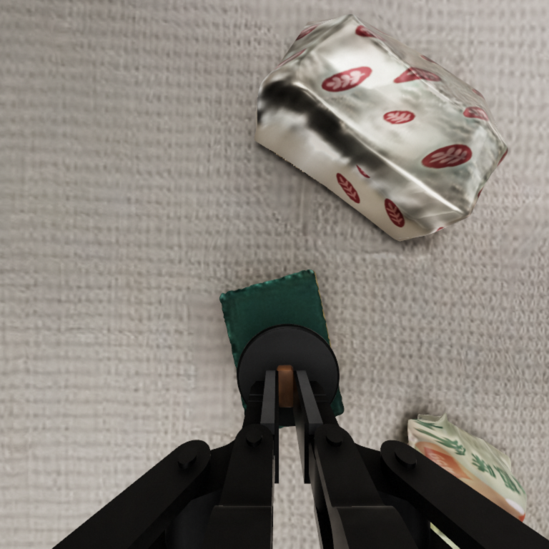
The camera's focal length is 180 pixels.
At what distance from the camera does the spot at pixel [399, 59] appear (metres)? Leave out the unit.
0.100

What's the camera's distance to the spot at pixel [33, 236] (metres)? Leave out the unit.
0.140

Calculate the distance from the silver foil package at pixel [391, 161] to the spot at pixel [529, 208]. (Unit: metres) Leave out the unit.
0.136

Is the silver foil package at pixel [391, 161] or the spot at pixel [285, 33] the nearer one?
silver foil package at pixel [391, 161]

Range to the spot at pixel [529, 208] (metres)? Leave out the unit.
0.144

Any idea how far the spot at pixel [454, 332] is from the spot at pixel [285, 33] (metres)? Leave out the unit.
0.267

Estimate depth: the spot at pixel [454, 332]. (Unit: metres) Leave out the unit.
0.145

